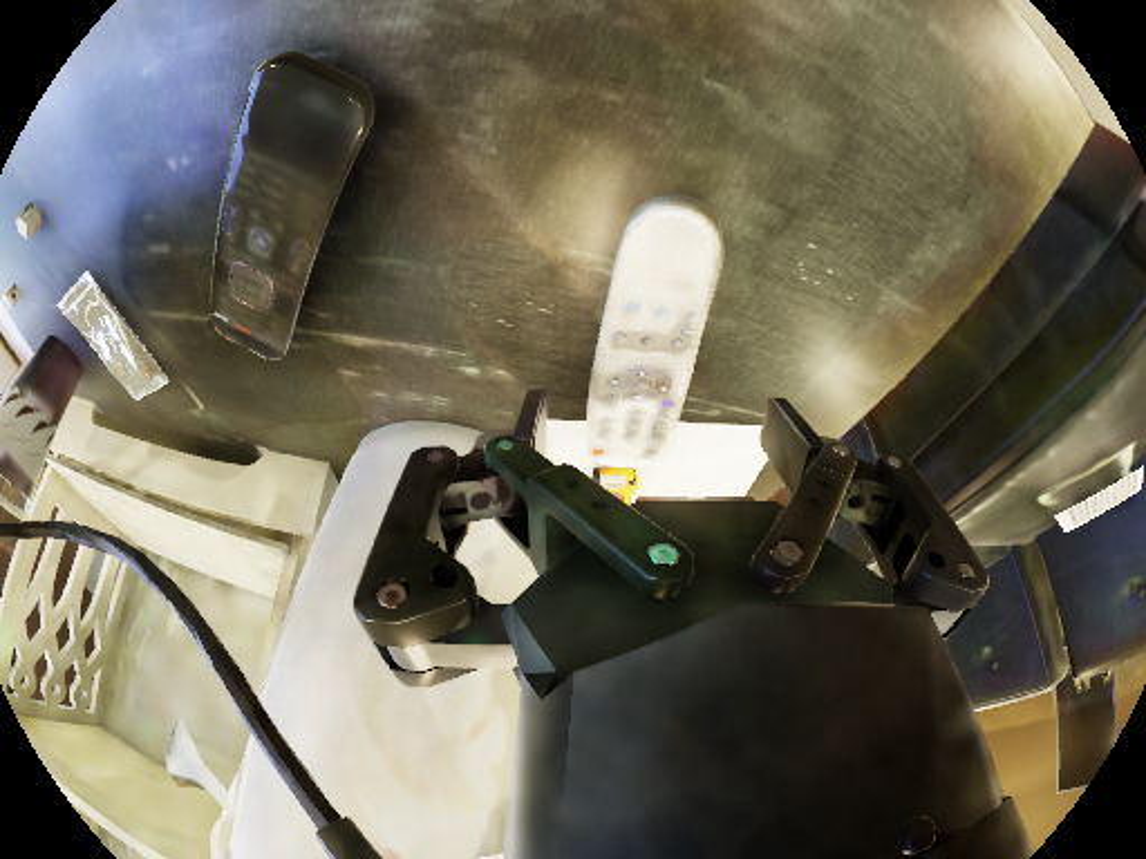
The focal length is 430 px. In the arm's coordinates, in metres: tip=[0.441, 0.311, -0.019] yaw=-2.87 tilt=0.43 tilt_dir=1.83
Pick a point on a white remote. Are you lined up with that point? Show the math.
White remote: at (668, 329)
Spot straight below the gripper: (650, 361)
Gap right in the picture ≈ 0.005 m
Gap up in the picture ≈ 0.018 m
Picture right, in the arm's axes = (cos(yaw), sin(yaw)) = (cos(-2.87), sin(-2.87)) = (-0.963, -0.268)
Picture up, in the arm's axes = (-sin(yaw), cos(yaw)) = (0.268, -0.963)
Move = gap right × picture right + gap up × picture up = 0.005 × (-0.963, -0.268) + 0.018 × (0.268, -0.963) = (0.000, -0.019) m
New position = tip + move = (0.441, 0.311) + (0.000, -0.019) = (0.441, 0.292) m
Distance to move = √(0.000² + (-0.019)²) = 0.019 m
Lined up (within 0.02 m)? 0.019 < 0.02, so yes
